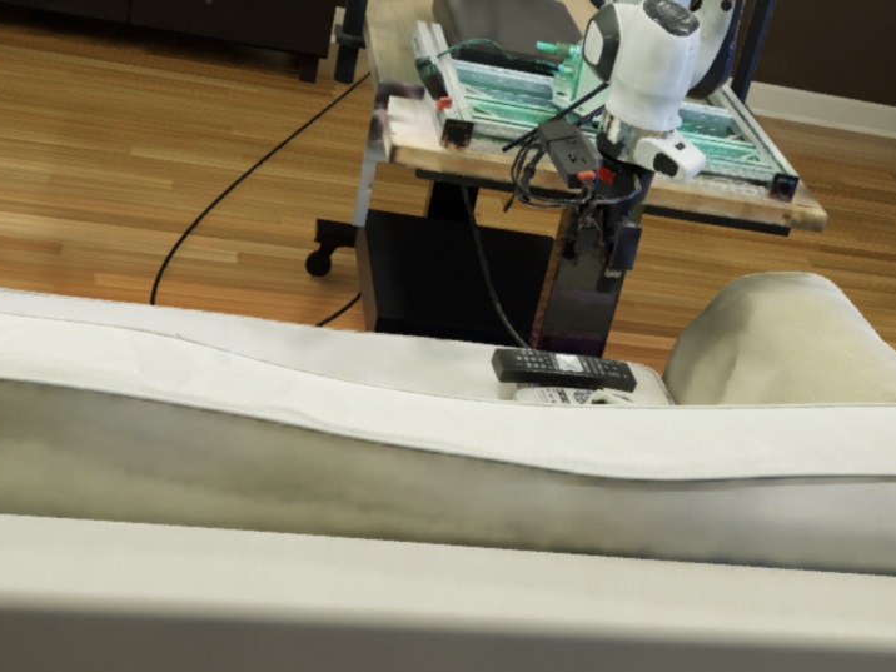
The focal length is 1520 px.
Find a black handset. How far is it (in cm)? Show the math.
Location: (600, 374)
Edge pixels: (492, 364), (633, 375)
Size in pixels = √((633 − 492)² + (375 − 364)²) = 141 px
Real size ≈ 19.1 cm
Depth = focal length × real size ÷ size in pixels = 1520 × 19.1 ÷ 141 = 205.9 cm
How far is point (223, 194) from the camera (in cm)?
345.3
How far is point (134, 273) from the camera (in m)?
3.033
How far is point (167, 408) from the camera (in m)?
1.046
